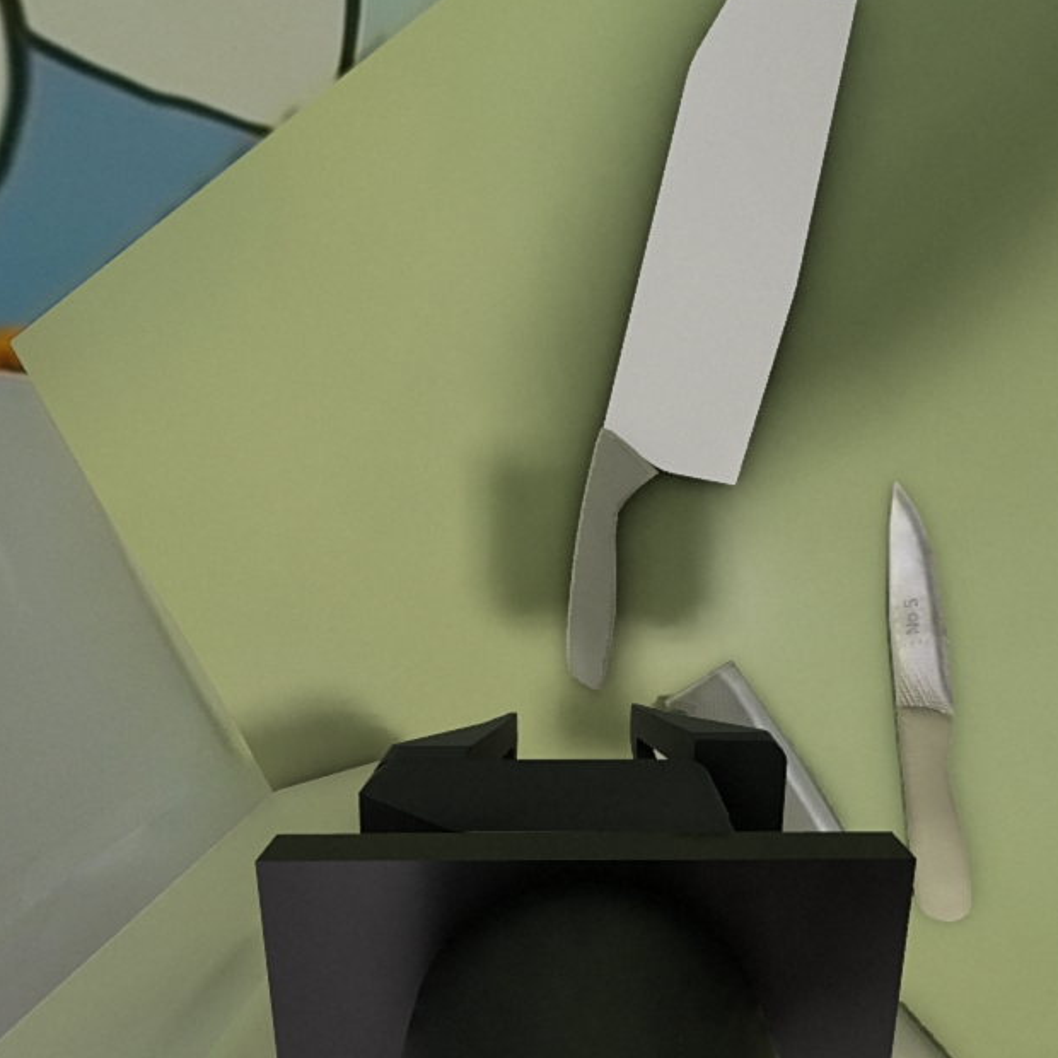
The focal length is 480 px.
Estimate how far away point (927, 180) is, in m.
0.195
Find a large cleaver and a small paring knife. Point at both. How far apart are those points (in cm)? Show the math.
Large cleaver: at (724, 290), depth: about 20.6 cm
Small paring knife: at (937, 840), depth: about 23.8 cm
Difference in the image plane: about 27.8 cm
Depth difference = 23.8 - 20.6 = 3.2 cm
Straight-line distance = sqrt(difference in the image plane^2 + depth difference^2) = sqrt(27.8^2 + 3.2^2) = 28.0 cm
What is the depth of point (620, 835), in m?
0.080
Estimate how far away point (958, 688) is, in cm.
23.3
